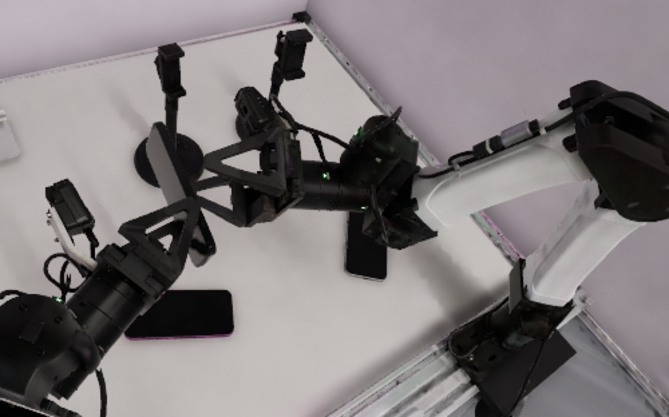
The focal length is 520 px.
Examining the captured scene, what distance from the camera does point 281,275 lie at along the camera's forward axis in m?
0.794

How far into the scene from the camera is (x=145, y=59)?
0.979 meters

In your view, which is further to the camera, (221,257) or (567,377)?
(567,377)

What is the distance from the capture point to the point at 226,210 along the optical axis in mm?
592

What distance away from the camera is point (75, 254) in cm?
45.0

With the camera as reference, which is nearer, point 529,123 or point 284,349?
point 529,123

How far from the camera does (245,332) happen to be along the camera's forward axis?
72.6cm

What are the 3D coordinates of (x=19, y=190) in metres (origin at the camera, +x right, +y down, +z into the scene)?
(-0.468, -0.027, 0.752)

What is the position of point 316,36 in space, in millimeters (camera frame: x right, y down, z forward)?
(-42, -379, 1170)

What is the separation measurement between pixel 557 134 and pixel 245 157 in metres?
0.546

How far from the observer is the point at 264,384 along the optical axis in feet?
2.266

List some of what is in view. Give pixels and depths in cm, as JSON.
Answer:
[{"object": "black phone stand", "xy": [292, 50], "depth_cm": 78.3}]

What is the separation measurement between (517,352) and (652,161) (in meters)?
0.415

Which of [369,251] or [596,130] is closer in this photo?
[596,130]

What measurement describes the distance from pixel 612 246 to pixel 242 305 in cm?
47.6

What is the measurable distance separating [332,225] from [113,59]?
522 mm

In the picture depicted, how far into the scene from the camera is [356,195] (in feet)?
1.960

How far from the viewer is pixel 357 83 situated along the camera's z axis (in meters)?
1.116
